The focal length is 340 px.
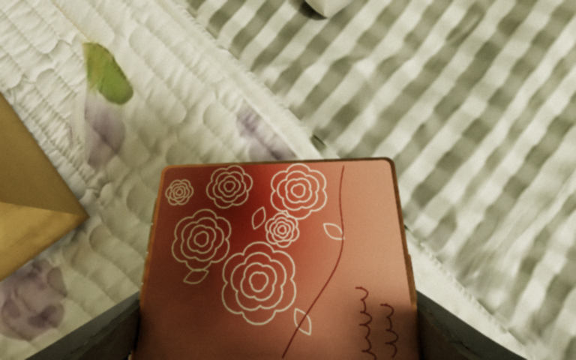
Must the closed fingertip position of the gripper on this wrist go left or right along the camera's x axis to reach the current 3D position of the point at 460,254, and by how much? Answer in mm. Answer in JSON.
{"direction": "right", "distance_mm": 90}

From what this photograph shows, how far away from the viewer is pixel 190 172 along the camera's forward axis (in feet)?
0.33

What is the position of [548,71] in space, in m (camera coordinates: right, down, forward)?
(0.136, -0.057, 0.179)

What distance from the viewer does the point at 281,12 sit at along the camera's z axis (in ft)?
0.63

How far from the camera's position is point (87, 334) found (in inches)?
2.82

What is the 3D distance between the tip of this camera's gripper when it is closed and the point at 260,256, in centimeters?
2.0

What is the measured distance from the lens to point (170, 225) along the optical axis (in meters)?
0.10

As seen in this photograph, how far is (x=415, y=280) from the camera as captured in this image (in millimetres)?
170

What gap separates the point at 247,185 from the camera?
99 millimetres

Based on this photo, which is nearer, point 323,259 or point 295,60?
point 323,259

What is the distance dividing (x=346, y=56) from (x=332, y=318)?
0.14 m

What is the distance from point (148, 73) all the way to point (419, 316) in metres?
0.18

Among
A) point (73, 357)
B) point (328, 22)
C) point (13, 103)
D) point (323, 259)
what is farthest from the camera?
point (13, 103)

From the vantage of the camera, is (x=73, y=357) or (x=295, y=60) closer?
(x=73, y=357)

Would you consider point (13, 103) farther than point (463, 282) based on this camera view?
Yes

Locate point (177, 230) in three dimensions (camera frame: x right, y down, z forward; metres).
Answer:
(-0.031, 0.014, 0.094)

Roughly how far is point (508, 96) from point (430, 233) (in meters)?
0.08

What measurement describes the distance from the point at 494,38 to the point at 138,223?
0.22m

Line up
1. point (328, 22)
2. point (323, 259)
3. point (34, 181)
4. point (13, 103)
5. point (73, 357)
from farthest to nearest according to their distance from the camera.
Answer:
point (13, 103) → point (328, 22) → point (34, 181) → point (323, 259) → point (73, 357)

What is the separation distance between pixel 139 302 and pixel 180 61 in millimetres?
145

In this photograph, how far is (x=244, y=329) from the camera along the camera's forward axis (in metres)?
0.08

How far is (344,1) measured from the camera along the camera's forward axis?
17.9 centimetres

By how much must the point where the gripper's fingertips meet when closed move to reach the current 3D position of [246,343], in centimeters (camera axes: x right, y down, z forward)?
(-0.7, 0.2, -2.0)

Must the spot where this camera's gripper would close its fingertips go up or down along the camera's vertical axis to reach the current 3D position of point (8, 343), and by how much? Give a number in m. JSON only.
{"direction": "down", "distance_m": 0.049}

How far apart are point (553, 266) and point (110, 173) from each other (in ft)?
0.80

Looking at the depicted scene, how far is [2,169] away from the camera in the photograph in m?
0.15

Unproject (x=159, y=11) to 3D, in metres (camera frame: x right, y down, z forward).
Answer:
(-0.074, -0.096, 0.195)
